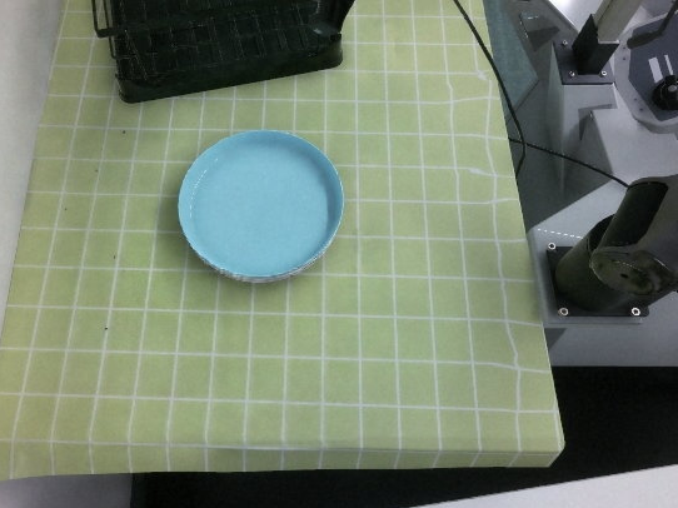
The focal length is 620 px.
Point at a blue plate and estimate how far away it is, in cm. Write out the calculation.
Location: (289, 203)
Opposite edges: (177, 203), (344, 203)
Size in pixels = 344 - 177 = 167 px
Real size ≈ 18.8 cm
Depth = focal length * real size / size in pixels = 620 * 18.8 / 167 = 69.8 cm
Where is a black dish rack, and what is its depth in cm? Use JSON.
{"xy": [136, 26], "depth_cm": 68.4}
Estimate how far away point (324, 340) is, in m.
0.66
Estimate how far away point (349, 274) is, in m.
0.69
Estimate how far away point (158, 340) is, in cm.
66.8
